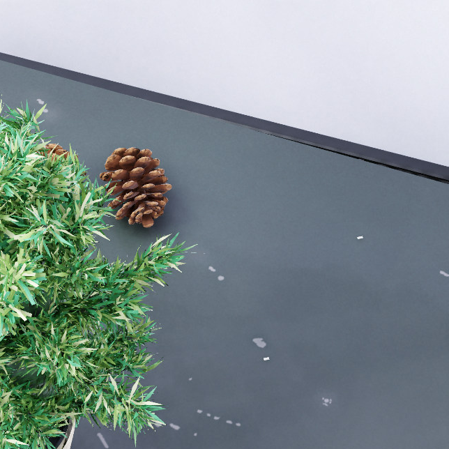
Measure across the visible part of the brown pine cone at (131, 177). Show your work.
Real size ~ 6.0 cm
Edge pixels: (117, 148), (153, 223)
Size in the image = sqrt((153 - 117)**2 + (223 - 148)**2) = 83 px
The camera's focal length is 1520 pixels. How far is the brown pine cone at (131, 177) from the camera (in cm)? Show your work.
Distance = focal length * real size / size in the image = 1520 * 6.0 / 83 = 109.9 cm
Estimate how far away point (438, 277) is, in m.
1.090
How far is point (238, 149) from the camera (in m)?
1.158
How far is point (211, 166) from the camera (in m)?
1.146
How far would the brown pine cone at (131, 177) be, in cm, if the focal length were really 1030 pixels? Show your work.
Distance = focal length * real size / size in the image = 1030 * 6.0 / 83 = 74.5 cm
